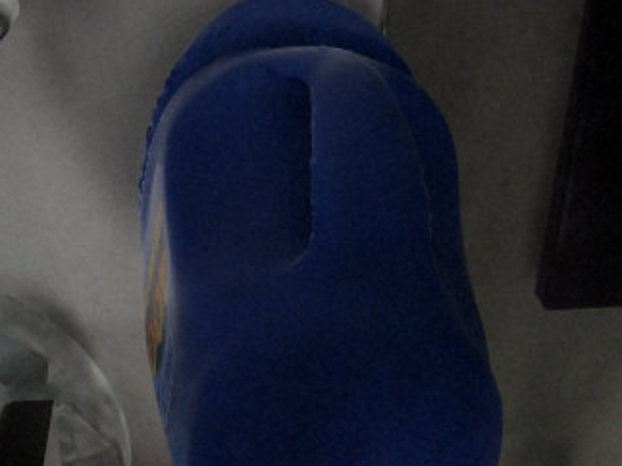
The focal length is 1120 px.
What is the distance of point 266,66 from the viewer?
0.590 ft

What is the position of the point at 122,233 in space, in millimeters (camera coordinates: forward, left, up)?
(239, 41, 0)

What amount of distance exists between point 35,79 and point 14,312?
57 mm

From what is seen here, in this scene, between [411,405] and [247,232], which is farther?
[247,232]

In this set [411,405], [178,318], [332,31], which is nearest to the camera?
[411,405]

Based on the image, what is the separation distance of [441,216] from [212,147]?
0.04 metres

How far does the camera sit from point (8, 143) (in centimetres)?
22.1

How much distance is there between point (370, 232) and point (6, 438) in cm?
5.3

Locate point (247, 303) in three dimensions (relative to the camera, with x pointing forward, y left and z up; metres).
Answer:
(0.150, 0.009, -0.009)

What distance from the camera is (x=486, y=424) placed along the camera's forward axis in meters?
0.15

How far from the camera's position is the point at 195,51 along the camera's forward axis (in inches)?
7.84

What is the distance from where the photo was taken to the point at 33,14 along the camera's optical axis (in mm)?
205

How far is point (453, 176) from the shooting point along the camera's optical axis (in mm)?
191

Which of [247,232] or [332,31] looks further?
[332,31]

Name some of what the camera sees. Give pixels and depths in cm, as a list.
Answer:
- blue bottle (362, 305): 14.2 cm

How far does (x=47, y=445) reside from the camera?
13.8 cm

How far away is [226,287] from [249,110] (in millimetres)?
37

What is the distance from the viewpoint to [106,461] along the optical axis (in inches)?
10.41
